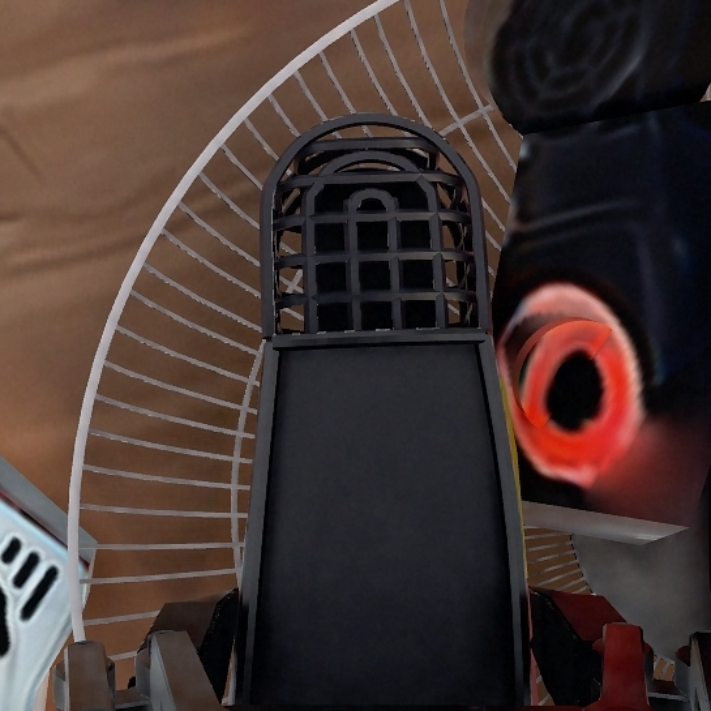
Looking at this photo, what's the depth of pixel column 376, row 292?
(A) 2.6in (B) 8.9in (C) 4.8in

(B) 8.9in

the white wire basket seen at column 375, row 9 further than 5in from cam
(A) Yes (B) No

(A) Yes

Could you estimate how far pixel column 444, row 542 is from the camera?
(A) 11.8in (B) 8.2in

(B) 8.2in

The black plastic casing seen at column 433, row 566 is how far from the camera?
(A) 4.5in (B) 8.2in

(B) 8.2in

What distance is pixel column 484, row 575 from the camera at?
(A) 12.7in (B) 8.2in

(B) 8.2in

So is pixel column 621, row 428 further from the camera than 19in, would you say?
(A) No (B) Yes

(A) No

Distance, the white wire basket seen at column 375, row 9 to the black plastic casing seen at column 433, row 566?
(A) 3.7in (B) 6.6in

(B) 6.6in

Length of the straight line joining pixel column 376, row 292 and pixel column 617, row 133?
(A) 1.3in (B) 0.7in (C) 2.7in (D) 5.3in

(C) 2.7in

